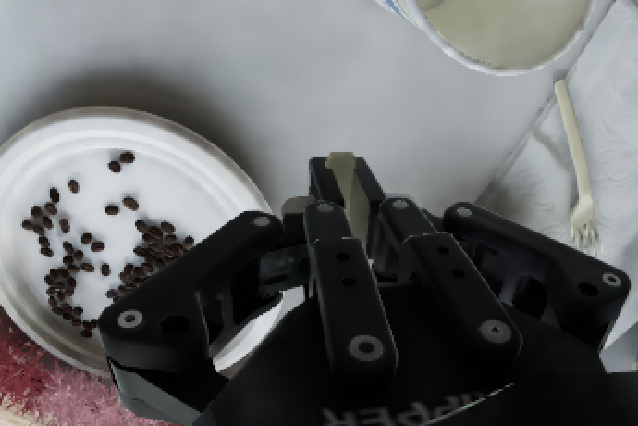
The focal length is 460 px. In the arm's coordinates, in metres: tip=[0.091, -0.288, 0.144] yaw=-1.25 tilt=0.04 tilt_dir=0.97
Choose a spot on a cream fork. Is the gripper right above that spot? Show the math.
Cream fork: pixel (581, 212)
Where the gripper would land: (306, 111)
Error right in the picture ≈ 0.218 m
Error up in the picture ≈ -0.071 m
Picture right, in the arm's axes = (cos(yaw), sin(yaw)) = (cos(-1.25), sin(-1.25)) = (0.315, -0.949)
Picture up, in the arm's axes = (-sin(yaw), cos(yaw)) = (0.949, 0.315)
Move = error right × picture right + error up × picture up = 0.218 × (0.315, -0.949) + (-0.071) × (0.949, 0.315) = (0.001, -0.229) m
Goal = tip + move = (0.091, -0.288) + (0.001, -0.229) = (0.092, -0.517) m
Length of the move = √(0.001² + (-0.229)²) = 0.229 m
Lined up (within 0.02 m)? 0.229 ≥ 0.02, so no
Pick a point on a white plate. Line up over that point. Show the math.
White plate: pixel (45, 154)
Where the gripper would land: (306, 111)
Error right in the picture ≈ -0.161 m
Error up in the picture ≈ -0.018 m
Picture right, in the arm's axes = (cos(yaw), sin(yaw)) = (cos(-1.25), sin(-1.25)) = (0.315, -0.949)
Picture up, in the arm's axes = (-sin(yaw), cos(yaw)) = (0.949, 0.315)
Move = error right × picture right + error up × picture up = -0.161 × (0.315, -0.949) + (-0.018) × (0.949, 0.315) = (-0.068, 0.147) m
Goal = tip + move = (0.091, -0.288) + (-0.068, 0.147) = (0.023, -0.141) m
Length of the move = √((-0.068)² + 0.147²) = 0.162 m
Lined up before the move (within 0.02 m)? 0.162 ≥ 0.02, so no
